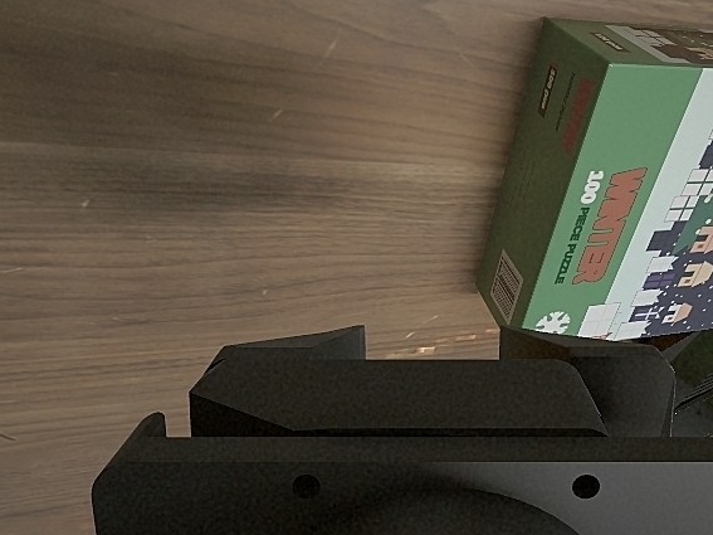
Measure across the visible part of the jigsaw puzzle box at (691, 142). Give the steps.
Real span ≈ 16.2 cm
Opposite edges: (673, 333), (703, 29)
Span in the image = sqrt((703 - 673)^2 + (333 - 29)^2) = 305 px
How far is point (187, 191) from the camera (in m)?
0.259
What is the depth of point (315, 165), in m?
0.270
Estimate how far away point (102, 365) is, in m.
0.298
